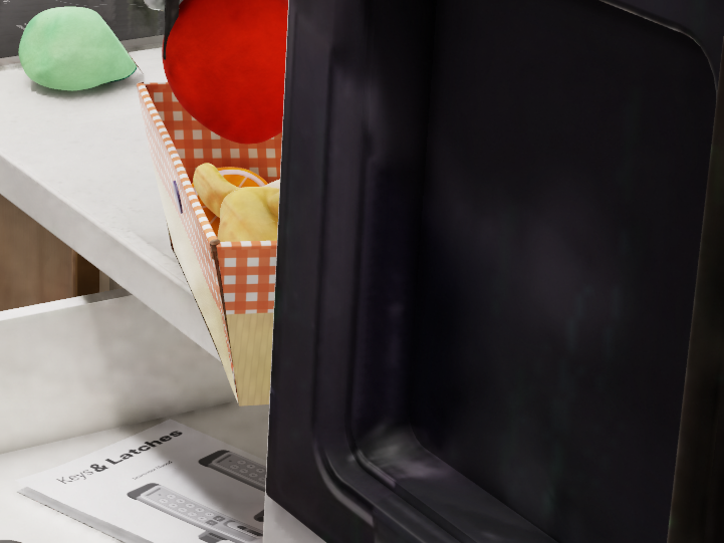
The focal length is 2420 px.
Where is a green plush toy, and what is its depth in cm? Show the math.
Pixel: (95, 60)
Edge pixels: (20, 60), (116, 36)
Span in the image = sqrt((116 - 20)**2 + (60 - 36)**2) = 99 px
True span ~ 7.1 cm
Depth = focal length * true span / span in the image = 2420 * 7.1 / 99 = 173.6 cm
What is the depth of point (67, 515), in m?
1.46
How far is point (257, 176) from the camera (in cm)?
141.0
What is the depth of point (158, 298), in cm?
142.4
